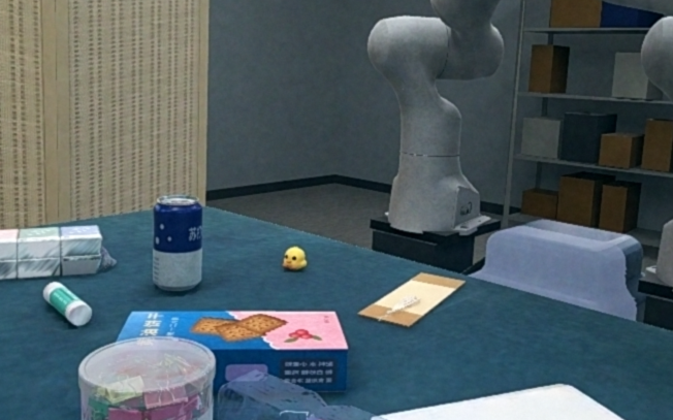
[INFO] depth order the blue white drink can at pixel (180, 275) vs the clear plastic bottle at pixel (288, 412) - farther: the blue white drink can
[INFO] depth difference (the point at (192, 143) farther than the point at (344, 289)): 108.7 cm
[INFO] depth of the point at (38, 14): 157.4 cm
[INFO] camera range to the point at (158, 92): 190.2 cm
